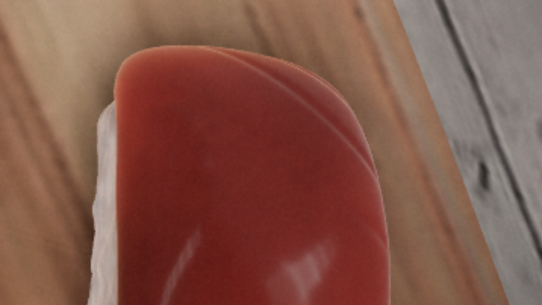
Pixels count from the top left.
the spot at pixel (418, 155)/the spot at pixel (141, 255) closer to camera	The spot at pixel (141, 255).
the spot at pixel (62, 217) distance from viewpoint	9.8cm.
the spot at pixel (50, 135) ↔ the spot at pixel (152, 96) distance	2.2cm.
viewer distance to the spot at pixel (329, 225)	8.0cm.
